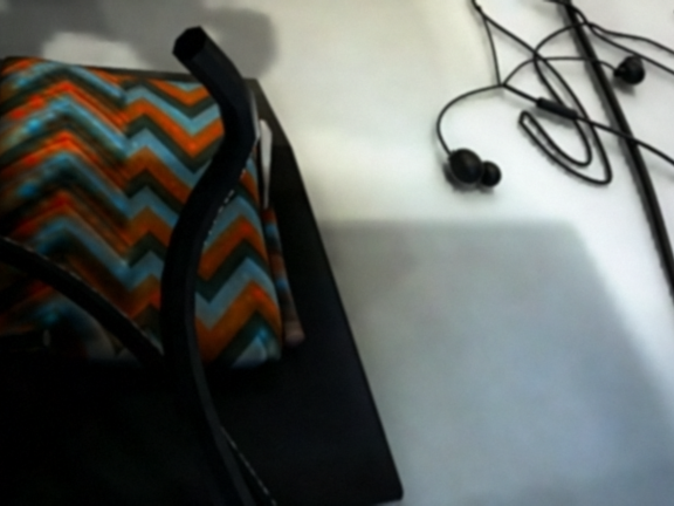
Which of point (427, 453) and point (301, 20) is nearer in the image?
point (427, 453)

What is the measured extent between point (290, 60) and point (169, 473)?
18.9cm

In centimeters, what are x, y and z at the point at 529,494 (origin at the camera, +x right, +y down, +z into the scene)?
(6.1, 7.6, 23.7)

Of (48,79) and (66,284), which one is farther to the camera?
(48,79)

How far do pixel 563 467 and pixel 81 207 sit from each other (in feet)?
0.569

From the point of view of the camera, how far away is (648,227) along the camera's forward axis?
1.123 feet

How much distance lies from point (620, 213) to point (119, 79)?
226mm

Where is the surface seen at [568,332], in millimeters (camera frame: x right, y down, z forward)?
(87, 30, 285)

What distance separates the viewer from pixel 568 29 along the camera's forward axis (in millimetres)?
406

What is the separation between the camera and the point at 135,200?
0.209m

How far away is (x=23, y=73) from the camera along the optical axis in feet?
0.731

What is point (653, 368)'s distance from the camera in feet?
0.958

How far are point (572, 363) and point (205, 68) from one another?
0.199m

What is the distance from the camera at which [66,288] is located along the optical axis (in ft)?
0.532

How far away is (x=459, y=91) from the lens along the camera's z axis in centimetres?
34.5

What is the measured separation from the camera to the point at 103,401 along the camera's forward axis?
18.5 cm

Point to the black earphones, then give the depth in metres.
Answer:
(490, 176), 0.306 metres
